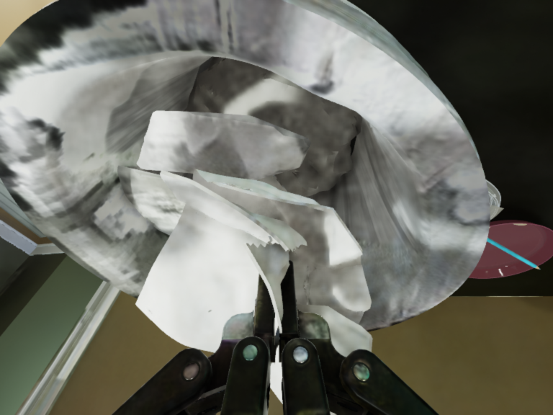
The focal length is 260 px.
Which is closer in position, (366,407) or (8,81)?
(366,407)

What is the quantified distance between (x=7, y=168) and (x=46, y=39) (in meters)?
0.092

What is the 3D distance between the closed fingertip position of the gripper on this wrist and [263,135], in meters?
0.069

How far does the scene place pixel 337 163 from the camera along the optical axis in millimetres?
271

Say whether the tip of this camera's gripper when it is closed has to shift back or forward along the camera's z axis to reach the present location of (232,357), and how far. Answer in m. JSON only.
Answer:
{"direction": "back", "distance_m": 0.045}

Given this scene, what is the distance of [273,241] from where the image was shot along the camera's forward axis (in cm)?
14.6

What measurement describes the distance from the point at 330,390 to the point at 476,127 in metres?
0.422

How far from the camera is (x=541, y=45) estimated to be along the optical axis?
0.955 ft

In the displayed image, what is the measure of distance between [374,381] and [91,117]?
0.182m

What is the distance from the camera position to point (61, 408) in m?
0.809

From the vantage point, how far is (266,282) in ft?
0.268

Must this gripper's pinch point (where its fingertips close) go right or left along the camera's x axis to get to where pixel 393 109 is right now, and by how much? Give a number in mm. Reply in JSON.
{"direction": "right", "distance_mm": 41}

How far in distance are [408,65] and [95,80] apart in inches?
4.75

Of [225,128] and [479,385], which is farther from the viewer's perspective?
[479,385]

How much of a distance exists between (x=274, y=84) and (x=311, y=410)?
211 mm

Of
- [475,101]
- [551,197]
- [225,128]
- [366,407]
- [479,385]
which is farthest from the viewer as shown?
[479,385]

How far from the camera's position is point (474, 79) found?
324mm

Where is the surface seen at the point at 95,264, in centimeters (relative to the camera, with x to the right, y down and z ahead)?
(-15.0, 4.7, 21.6)

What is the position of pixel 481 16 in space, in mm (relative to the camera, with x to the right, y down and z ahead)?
(220, -205, 281)

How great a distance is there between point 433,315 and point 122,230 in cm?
74.9

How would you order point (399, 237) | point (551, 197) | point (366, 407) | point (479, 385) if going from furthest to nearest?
point (479, 385), point (551, 197), point (399, 237), point (366, 407)

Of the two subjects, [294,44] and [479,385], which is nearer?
[294,44]

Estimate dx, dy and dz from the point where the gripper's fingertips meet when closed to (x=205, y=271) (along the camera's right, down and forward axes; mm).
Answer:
(-43, 6, 30)

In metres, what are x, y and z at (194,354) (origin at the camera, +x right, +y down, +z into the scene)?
(-0.027, 0.048, 0.085)

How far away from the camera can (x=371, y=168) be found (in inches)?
9.15

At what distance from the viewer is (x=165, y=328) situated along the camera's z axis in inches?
6.43

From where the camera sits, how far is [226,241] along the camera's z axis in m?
0.147
